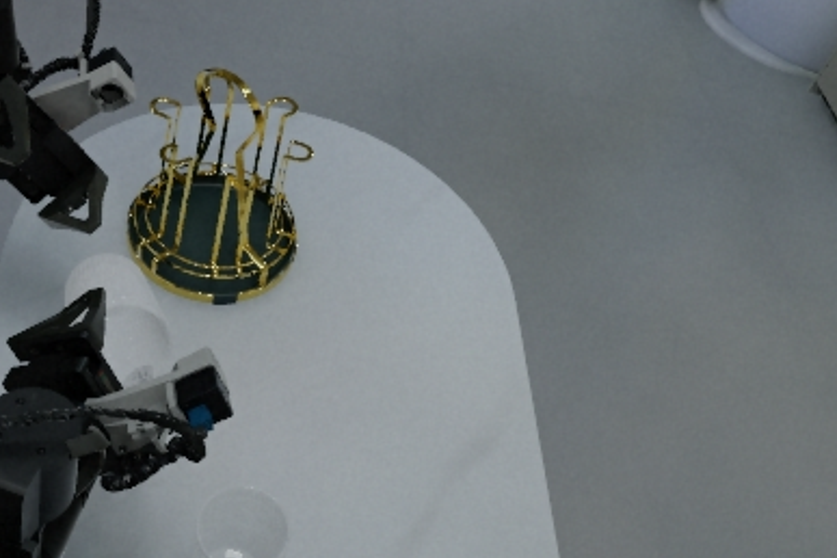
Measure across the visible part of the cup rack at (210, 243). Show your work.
True size ~ 25.1 cm
Edge pixels: (198, 300), (242, 80)
Size in pixels = sqrt((242 - 198)**2 + (300 - 80)**2) = 224 px
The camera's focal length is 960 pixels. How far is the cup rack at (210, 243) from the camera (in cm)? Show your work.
Distance from the camera = focal length * true size / size in pixels = 960 * 25.1 / 224 = 107.6 cm
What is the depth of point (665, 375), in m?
1.645
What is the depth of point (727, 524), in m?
1.454
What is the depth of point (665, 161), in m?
2.087
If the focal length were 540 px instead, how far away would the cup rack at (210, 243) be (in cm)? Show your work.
Distance from the camera = focal length * true size / size in pixels = 540 * 25.1 / 224 = 60.5 cm
